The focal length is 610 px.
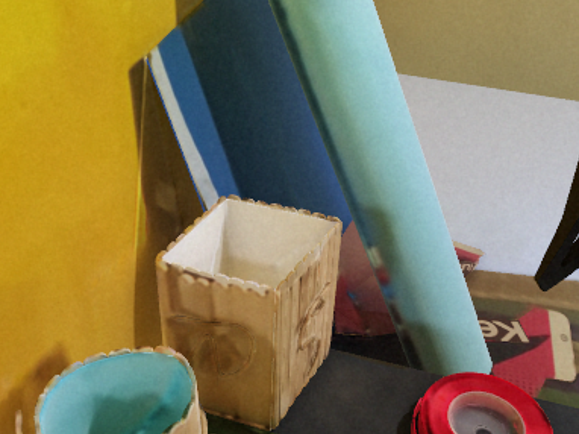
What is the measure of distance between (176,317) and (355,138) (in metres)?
0.31

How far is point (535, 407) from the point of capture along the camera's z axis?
447 mm

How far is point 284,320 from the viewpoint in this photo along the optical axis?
394mm

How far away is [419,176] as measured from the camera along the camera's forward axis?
0.66 m

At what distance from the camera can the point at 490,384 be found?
1.523ft

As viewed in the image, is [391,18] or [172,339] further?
[391,18]

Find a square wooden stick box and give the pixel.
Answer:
(246, 322)

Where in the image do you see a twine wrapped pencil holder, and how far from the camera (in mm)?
(137, 395), 331 mm

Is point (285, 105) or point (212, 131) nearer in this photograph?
point (212, 131)

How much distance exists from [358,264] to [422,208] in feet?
0.77

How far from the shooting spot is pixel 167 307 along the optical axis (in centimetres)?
40.8

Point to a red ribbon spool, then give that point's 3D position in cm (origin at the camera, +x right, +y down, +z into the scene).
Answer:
(484, 411), at (14.8, 14.8, 45.7)

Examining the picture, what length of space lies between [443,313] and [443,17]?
1.16 m

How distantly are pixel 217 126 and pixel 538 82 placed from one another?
4.046 feet

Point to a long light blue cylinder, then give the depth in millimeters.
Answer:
(358, 102), 623 millimeters

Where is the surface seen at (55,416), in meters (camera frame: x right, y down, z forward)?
(-0.112, 0.095, 0.302)

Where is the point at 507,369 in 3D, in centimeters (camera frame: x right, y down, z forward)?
(28.4, 19.9, 78.6)

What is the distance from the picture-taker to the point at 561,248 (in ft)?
0.97

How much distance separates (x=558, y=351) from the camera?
816mm

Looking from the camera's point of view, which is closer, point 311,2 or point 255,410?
point 255,410

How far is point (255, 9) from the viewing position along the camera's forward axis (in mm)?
801
